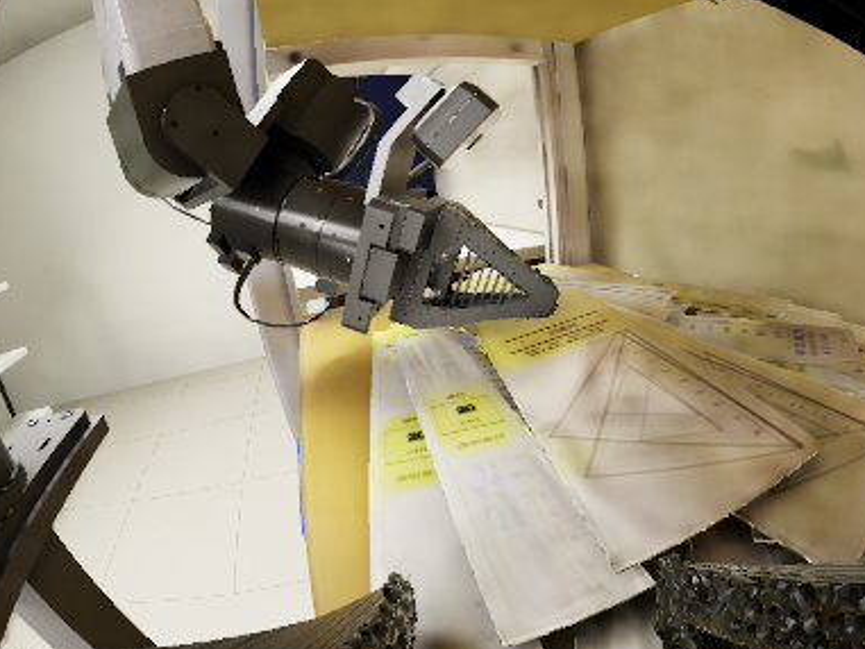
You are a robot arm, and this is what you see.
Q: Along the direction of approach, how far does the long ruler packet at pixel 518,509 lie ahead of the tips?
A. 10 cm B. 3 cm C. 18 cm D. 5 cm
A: B
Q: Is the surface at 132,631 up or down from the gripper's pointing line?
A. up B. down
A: B
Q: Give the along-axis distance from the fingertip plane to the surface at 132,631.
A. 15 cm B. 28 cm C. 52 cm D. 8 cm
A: D
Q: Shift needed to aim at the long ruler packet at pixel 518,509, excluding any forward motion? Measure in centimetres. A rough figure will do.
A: 0 cm to the left, 1 cm up
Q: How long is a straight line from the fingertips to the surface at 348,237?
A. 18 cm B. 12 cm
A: A
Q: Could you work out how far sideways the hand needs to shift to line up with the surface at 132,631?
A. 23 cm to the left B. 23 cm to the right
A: A
